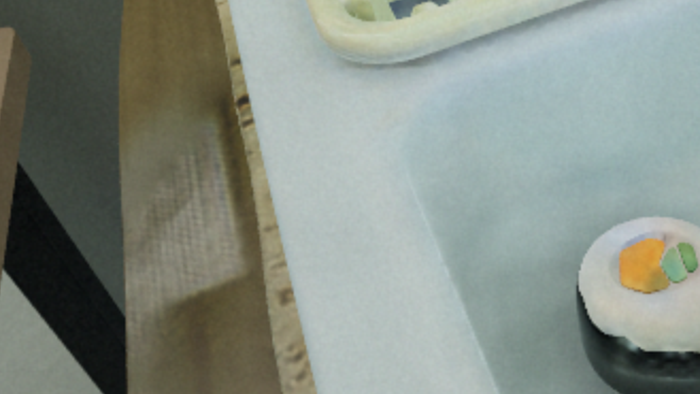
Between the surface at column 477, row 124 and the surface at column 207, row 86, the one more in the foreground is the surface at column 477, row 124.
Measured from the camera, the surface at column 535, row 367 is 194 millimeters away.
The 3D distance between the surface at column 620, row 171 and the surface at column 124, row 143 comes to 218 millimeters.
